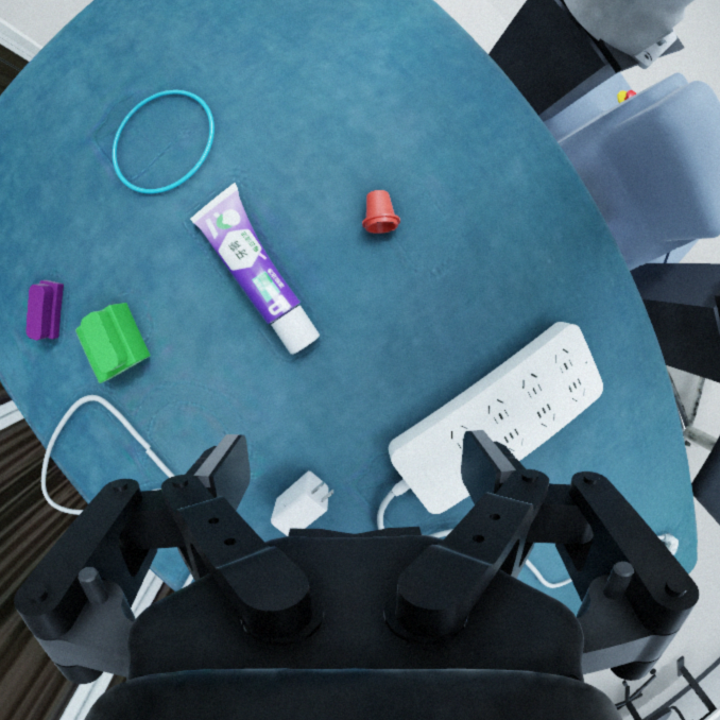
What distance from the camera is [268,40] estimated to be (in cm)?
28.5

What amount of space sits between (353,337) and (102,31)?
0.495m

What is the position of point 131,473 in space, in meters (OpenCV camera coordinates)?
(-0.264, 0.134, 0.373)

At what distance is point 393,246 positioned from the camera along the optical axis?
338 millimetres

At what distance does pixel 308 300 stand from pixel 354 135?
16.4 centimetres

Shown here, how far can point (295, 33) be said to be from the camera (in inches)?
11.22

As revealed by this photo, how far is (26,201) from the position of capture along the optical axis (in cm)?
29.8

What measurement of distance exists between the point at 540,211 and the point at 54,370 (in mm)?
564

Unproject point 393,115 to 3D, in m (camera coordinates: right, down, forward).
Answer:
(0.034, -0.234, 0.311)

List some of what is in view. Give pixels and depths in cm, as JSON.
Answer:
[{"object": "white adapter", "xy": [293, 508], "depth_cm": 33.4}, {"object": "green toy block", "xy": [109, 341], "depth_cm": 29.2}, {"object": "white power strip", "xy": [535, 390], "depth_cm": 34.4}, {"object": "purple toy block", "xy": [46, 323], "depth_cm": 31.1}]

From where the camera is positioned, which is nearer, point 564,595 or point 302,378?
point 302,378

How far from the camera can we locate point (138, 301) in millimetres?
335

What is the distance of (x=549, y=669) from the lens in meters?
0.040

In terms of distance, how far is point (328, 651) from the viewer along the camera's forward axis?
48 mm

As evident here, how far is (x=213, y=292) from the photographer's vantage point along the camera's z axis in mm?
338

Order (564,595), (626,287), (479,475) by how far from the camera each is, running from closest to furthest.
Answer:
(479,475) → (626,287) → (564,595)

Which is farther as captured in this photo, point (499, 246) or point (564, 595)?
point (564, 595)

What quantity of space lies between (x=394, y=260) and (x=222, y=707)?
34.6 cm
